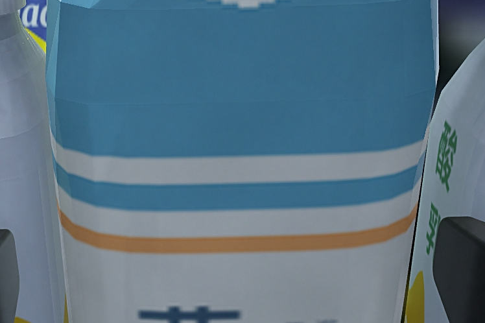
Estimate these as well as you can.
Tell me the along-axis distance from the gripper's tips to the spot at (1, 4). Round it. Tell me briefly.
3 centimeters along the approach axis.
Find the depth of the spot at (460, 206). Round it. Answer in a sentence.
The camera is 12 centimeters from the spot at (460, 206).
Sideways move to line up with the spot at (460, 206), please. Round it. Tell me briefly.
4 centimeters to the right.
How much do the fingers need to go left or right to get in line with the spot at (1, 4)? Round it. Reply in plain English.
4 centimeters to the left to line up with the spot at (1, 4).
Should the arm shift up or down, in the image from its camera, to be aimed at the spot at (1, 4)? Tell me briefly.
Up, toward the spot at (1, 4).
